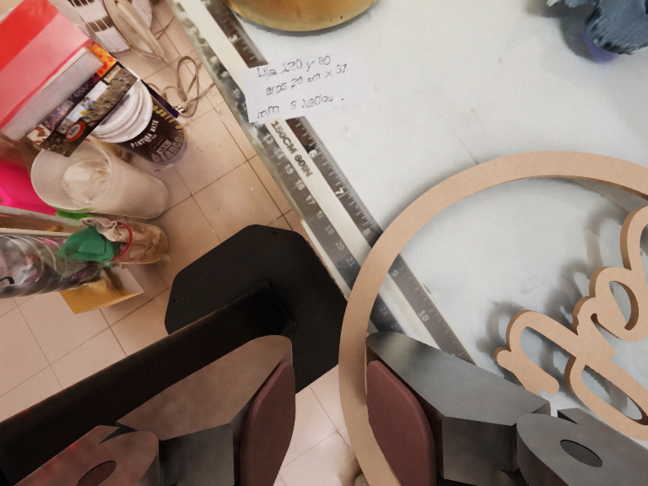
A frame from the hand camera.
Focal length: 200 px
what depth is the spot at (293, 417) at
about 7.7 cm

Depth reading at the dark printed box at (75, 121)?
about 59.6 cm

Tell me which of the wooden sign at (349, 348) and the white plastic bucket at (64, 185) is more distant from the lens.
the white plastic bucket

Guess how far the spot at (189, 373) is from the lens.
about 24.1 cm

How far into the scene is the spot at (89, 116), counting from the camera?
about 59.9 cm

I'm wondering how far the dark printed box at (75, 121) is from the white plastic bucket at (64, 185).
about 23.7 cm

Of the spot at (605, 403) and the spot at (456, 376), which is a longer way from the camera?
the spot at (605, 403)

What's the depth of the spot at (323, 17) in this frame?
about 10.0 cm

